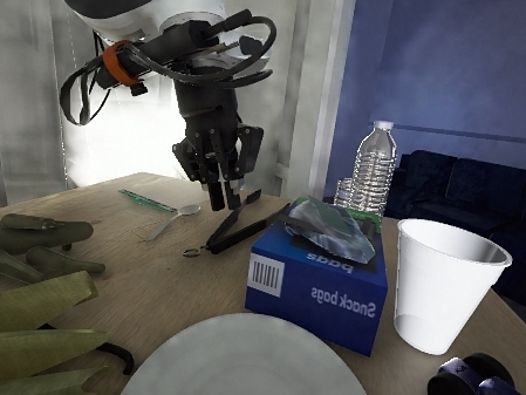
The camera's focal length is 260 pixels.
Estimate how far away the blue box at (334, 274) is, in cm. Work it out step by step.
True size ≈ 12.5 cm
Endpoints: (250, 250), (387, 290)
Size in pixels = √((387 - 250)² + (290 - 250)²) = 143 px
Depth = focal length × true size / size in pixels = 260 × 12.5 / 143 = 22.7 cm
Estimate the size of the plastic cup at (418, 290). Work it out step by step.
True size ≈ 12.4 cm
Endpoints: (393, 325), (464, 229)
Size in pixels = √((464 - 393)² + (325 - 229)²) = 119 px
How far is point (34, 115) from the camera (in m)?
0.976
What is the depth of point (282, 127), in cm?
100.9
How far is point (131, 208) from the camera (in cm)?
48.3
